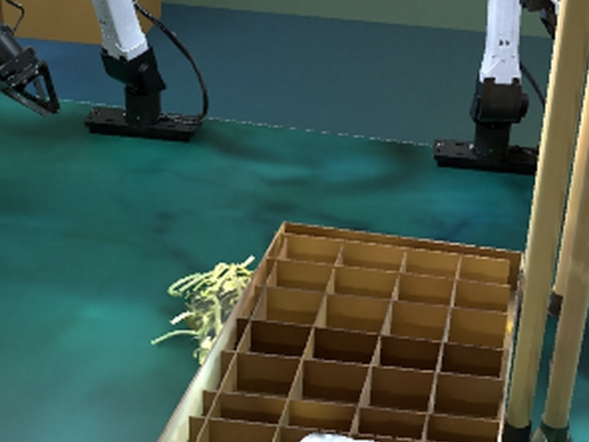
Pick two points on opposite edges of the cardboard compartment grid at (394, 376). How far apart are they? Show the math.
True size ~ 33.2 cm
Edge pixels: (221, 356), (501, 389)
Apparent size = sqrt((501 - 221)**2 + (389 - 356)**2) = 282 px
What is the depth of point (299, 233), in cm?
152.4
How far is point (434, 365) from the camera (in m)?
1.313
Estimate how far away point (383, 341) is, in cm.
130.6
